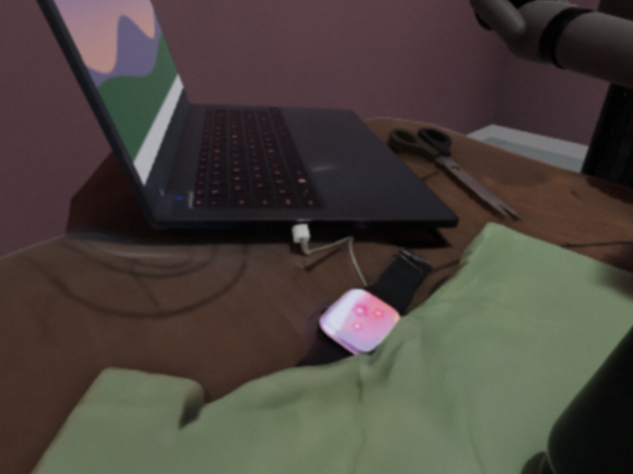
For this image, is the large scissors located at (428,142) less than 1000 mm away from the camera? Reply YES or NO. YES
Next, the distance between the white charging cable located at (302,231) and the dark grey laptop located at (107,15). Approximately 214 mm.
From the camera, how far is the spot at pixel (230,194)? Depth: 330 mm.
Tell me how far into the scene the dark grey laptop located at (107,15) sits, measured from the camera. That's 303 mm.
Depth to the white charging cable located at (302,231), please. It's 300 mm away.
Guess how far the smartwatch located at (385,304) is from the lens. It's about 253 mm away.
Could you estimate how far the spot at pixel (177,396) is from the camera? Around 183 mm.
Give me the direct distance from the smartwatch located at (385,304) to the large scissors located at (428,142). It's about 309 mm.
